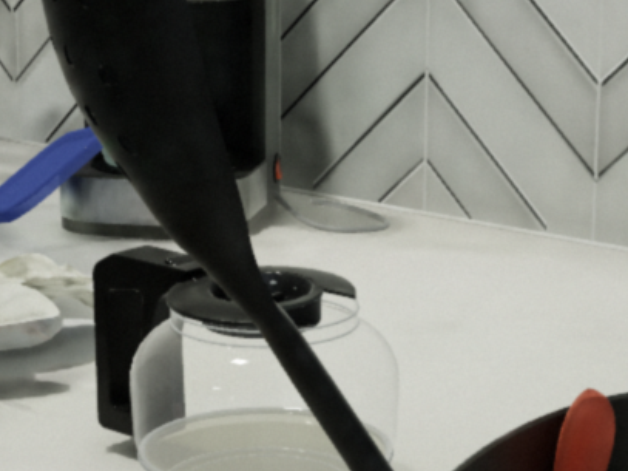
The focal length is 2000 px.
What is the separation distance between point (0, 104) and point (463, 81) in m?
0.516

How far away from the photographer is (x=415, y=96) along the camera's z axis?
1.523 m

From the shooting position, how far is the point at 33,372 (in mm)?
1140

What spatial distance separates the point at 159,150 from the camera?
445 millimetres

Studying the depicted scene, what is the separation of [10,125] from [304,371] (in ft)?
4.517

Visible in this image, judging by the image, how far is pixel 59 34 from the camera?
1.479 ft

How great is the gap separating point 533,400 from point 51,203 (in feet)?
1.930

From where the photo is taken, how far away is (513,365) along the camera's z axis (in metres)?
1.158

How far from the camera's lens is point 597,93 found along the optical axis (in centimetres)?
142.0

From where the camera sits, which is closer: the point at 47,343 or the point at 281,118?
the point at 47,343

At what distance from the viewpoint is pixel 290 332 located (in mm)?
472

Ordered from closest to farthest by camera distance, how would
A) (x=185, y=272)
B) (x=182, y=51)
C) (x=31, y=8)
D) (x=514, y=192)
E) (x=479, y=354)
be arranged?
(x=182, y=51)
(x=185, y=272)
(x=479, y=354)
(x=514, y=192)
(x=31, y=8)

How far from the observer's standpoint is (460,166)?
1.508 metres

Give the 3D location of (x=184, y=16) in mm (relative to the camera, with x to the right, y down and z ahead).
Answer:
(-28, -47, 429)

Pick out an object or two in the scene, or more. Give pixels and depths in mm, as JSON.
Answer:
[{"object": "blue slab", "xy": [45, 169], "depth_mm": 1483}, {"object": "red utensil", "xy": [584, 465], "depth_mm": 574}, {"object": "black slotted spoon", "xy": [124, 54], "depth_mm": 436}]

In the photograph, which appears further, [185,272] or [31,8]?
[31,8]

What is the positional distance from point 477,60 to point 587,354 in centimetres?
36.4

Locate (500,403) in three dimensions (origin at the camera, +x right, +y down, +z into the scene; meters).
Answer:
(0.102, 0.092, 1.089)
